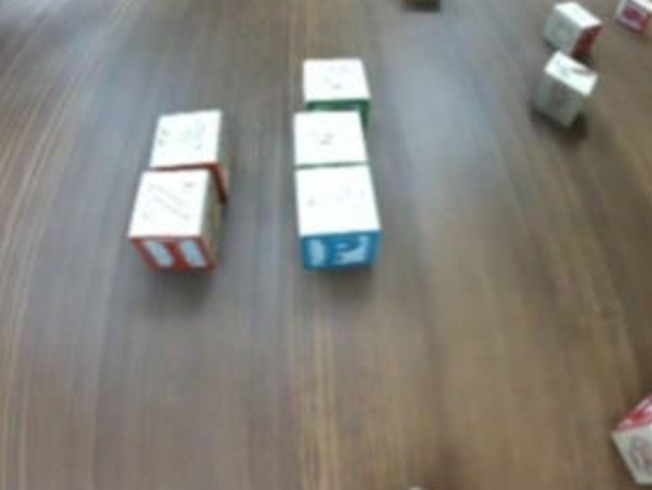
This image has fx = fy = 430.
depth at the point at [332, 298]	17.3 cm
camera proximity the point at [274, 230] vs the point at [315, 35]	the point at [274, 230]
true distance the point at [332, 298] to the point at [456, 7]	25.0 cm
